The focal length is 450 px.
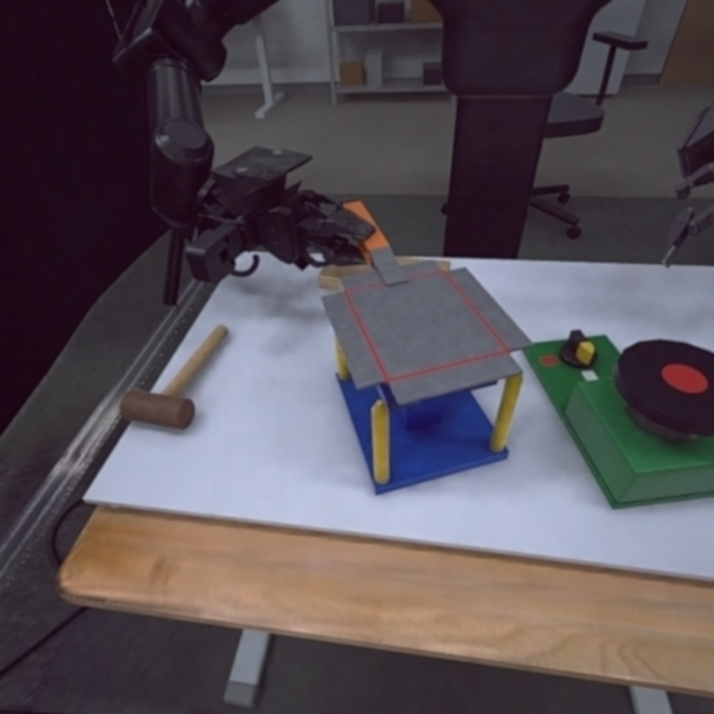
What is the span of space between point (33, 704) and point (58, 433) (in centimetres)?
69.0

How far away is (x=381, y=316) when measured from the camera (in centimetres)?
42.5

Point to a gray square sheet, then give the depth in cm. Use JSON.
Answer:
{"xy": [436, 331], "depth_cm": 40.6}

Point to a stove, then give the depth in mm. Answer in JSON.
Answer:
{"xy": [615, 429], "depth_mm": 414}

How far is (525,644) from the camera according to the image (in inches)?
14.39

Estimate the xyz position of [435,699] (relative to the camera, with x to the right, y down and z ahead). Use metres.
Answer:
(0.141, 0.616, 0.806)

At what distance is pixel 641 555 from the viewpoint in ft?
1.281

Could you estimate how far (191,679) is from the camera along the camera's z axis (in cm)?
84.7

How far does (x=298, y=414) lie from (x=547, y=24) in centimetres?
59.5

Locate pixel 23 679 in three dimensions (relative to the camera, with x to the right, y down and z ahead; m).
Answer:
(-0.640, 0.619, 0.861)

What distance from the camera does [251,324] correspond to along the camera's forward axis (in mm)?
659

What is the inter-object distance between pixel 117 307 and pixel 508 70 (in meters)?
1.636

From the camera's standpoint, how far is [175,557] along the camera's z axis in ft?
1.425

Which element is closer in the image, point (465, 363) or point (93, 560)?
point (465, 363)

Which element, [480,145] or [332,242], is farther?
[480,145]

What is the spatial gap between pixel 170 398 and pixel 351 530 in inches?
9.96

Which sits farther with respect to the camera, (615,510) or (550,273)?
(550,273)

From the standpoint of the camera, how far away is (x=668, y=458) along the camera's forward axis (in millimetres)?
388

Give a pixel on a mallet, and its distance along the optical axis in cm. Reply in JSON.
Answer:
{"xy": [158, 411], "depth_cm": 50.0}

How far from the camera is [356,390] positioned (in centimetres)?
53.1
